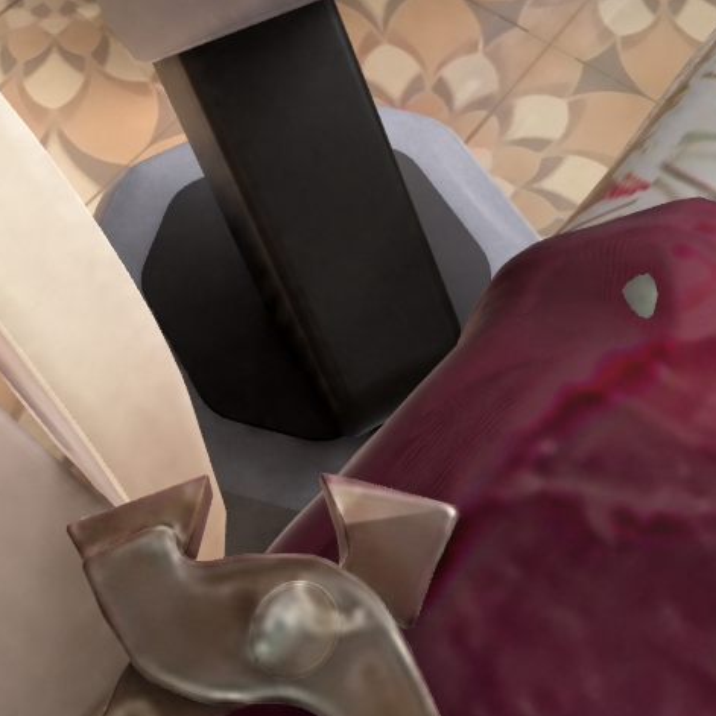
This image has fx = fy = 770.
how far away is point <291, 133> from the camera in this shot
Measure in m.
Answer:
Approx. 0.578 m
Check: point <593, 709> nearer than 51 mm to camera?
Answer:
No
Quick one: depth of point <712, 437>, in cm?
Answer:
Approx. 14.8 cm
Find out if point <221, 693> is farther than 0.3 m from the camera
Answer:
No
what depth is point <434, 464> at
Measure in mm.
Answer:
Approx. 156 mm
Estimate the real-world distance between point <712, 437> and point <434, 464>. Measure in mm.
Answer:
Approx. 52 mm
